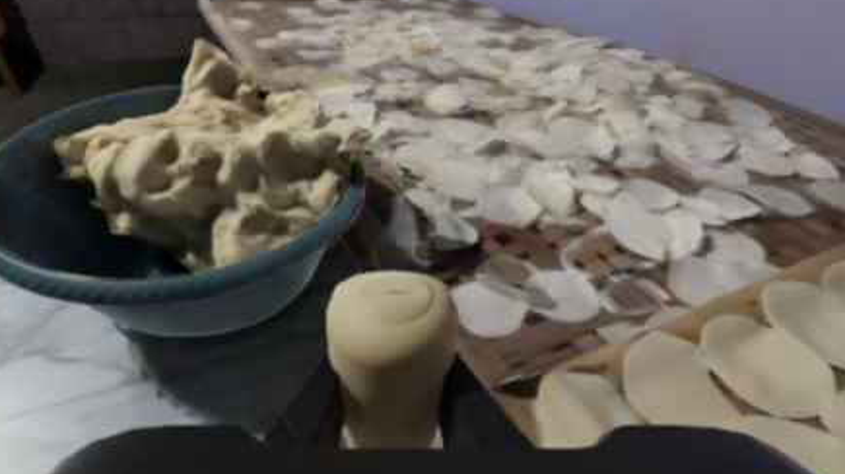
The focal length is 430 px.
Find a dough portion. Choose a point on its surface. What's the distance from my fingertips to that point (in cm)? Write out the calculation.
Where the fingertips would meet: pixel (389, 354), depth ~ 13.5 cm
Dough portion: pixel (375, 331), depth ~ 10.2 cm
Ahead = object depth - fingertip depth = 10.2 - 13.5 = -3.3 cm
Right of the fingertips ~ -0.4 cm
Down from the fingertips ~ -1.0 cm
Distance = sqrt(ahead**2 + right**2 + down**2) = sqrt((-3.3)**2 + (-0.4)**2 + (-1.0)**2) = 3.5 cm
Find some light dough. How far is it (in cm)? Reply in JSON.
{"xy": [177, 185], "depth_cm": 27.0}
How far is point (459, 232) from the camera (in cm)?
32.5
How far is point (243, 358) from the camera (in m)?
0.28
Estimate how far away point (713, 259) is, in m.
0.31
